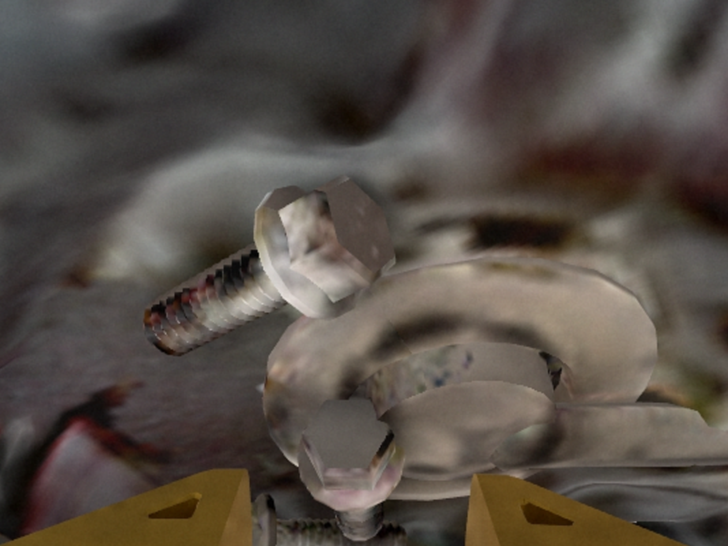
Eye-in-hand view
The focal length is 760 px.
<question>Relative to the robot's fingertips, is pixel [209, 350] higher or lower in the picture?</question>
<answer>Pixel [209, 350] is higher in the picture.</answer>
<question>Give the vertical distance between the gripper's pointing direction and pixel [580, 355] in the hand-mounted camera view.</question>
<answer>16 millimetres up in the tool frame.</answer>
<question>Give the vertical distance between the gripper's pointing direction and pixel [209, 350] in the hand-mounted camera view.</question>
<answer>15 millimetres up in the tool frame.</answer>
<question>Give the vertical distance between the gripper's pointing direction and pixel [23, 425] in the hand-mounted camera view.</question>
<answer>2 millimetres up in the tool frame.</answer>
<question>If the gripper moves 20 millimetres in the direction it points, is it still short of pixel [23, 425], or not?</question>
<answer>no</answer>
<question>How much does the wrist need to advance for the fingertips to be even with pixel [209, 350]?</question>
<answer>9 millimetres from the fingertips.</answer>
